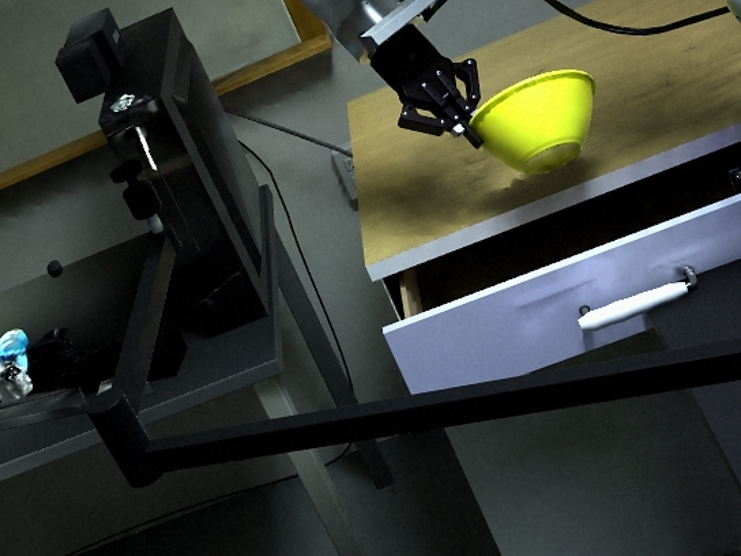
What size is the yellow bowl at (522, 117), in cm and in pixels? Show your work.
Real size: about 14.5 cm
Edges: (487, 151), (592, 98)
Apparent size = sqrt((592 - 487)^2 + (151 - 98)^2) = 118 px
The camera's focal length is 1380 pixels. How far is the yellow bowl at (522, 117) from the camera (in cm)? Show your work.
Depth = focal length * real size / apparent size = 1380 * 14.5 / 118 = 169.6 cm
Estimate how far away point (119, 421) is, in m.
1.243
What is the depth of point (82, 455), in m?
3.158
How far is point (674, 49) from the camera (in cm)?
204.4
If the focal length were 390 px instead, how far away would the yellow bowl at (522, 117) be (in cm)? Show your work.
Depth = focal length * real size / apparent size = 390 * 14.5 / 118 = 47.9 cm
